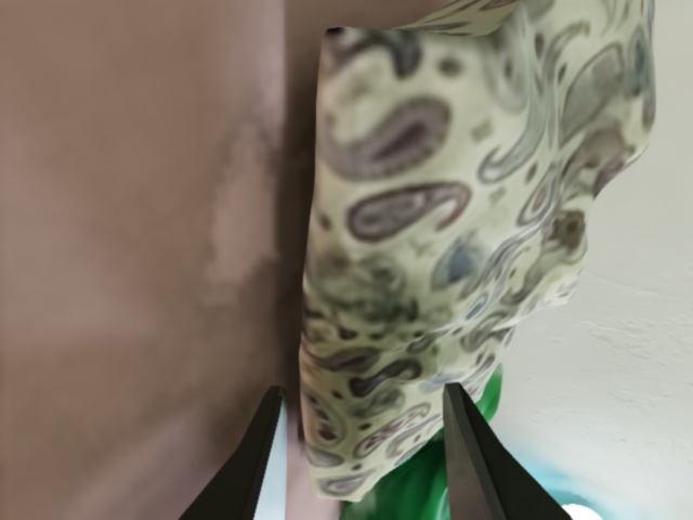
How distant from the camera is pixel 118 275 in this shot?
94 mm

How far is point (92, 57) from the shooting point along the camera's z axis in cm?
7.6

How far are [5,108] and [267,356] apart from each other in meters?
0.111

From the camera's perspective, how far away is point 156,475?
0.407 ft

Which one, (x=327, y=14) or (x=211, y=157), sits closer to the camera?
(x=211, y=157)

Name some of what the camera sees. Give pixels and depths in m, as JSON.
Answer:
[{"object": "paisley shirt", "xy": [506, 101], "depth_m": 0.093}]

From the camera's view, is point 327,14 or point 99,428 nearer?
point 99,428

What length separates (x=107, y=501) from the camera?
110 mm

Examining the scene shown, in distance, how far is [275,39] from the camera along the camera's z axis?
0.381 ft

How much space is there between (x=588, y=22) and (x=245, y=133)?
0.298 ft

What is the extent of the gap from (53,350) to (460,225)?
0.087m

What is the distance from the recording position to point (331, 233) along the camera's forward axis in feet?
0.379

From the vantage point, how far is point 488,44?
0.089 m

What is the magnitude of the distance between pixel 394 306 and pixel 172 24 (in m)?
0.079

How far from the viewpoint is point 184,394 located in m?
0.125

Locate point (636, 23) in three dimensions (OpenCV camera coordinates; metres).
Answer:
(0.084, -0.069, 0.144)

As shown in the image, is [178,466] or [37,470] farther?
[178,466]

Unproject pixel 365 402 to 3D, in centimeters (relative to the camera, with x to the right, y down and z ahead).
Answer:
(0.6, 4.6, 16.0)
